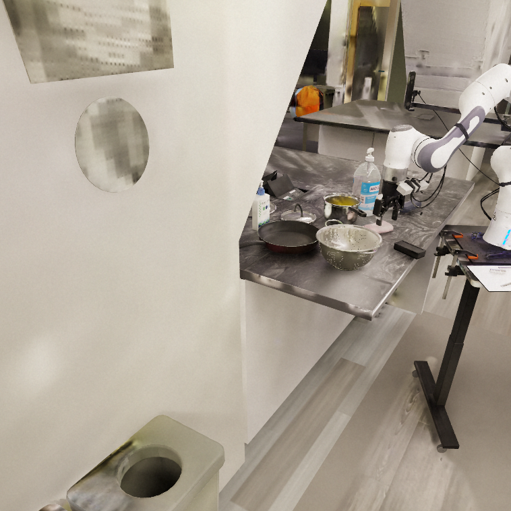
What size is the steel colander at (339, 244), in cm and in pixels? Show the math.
Real size ≈ 21.4 cm
Edge pixels: (317, 239), (374, 254)
Size in pixels = sqrt((374 - 317)^2 + (254 - 239)^2) = 59 px
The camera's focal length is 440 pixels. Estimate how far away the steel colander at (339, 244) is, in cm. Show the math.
Depth = focal length * real size / size in pixels = 440 * 21.4 / 59 = 159.6 cm
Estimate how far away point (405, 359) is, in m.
2.907
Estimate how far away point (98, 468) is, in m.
1.236
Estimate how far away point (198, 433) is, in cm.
135.4
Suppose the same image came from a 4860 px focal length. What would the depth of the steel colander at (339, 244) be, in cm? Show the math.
Depth = focal length * real size / size in pixels = 4860 * 21.4 / 59 = 1762.8 cm
